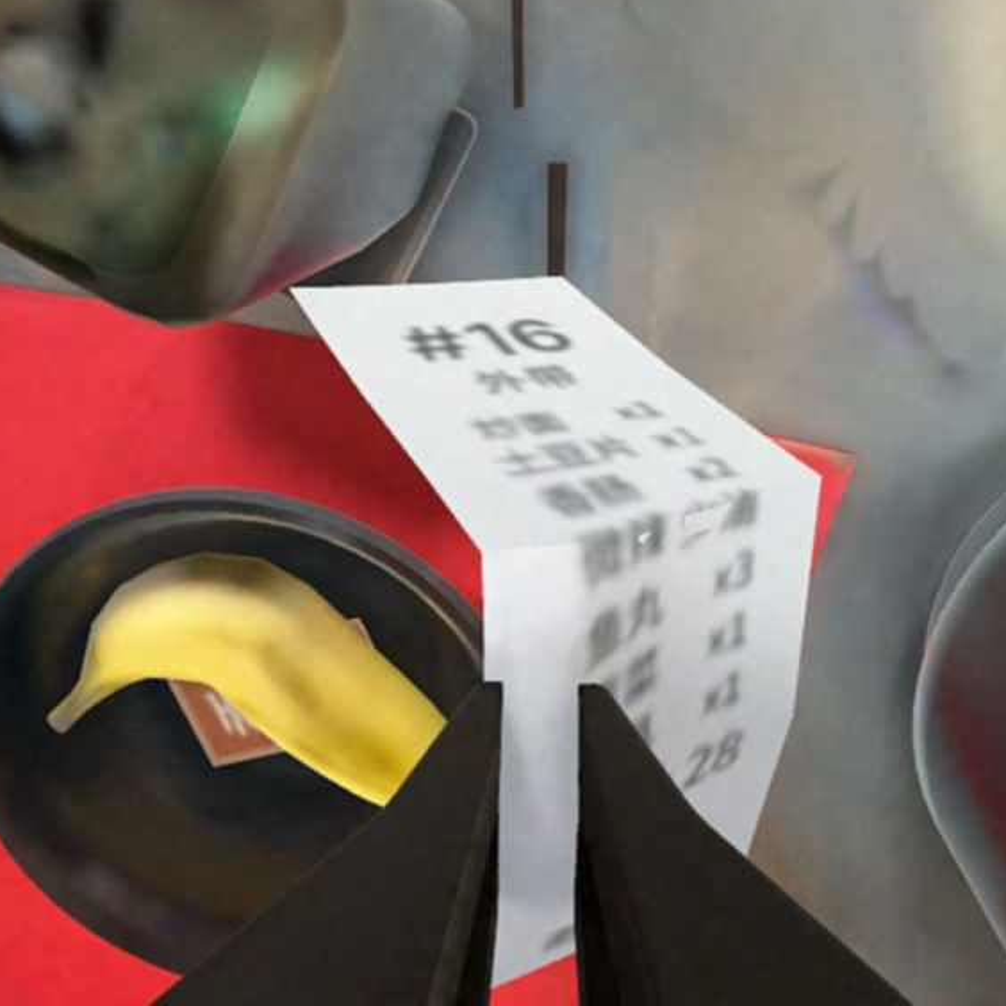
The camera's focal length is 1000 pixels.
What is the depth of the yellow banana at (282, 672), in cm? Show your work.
Physical span ~ 12.8 cm
Edge pixels: (91, 629), (436, 708)
Span in pixels = sqrt((436 - 91)**2 + (708 - 629)**2) = 354 px
Distance from the camera = focal length * physical span / span in pixels = 1000 * 12.8 / 354 = 36.2 cm
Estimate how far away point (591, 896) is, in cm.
10.1
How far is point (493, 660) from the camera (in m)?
0.114
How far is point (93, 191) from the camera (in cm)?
16.0
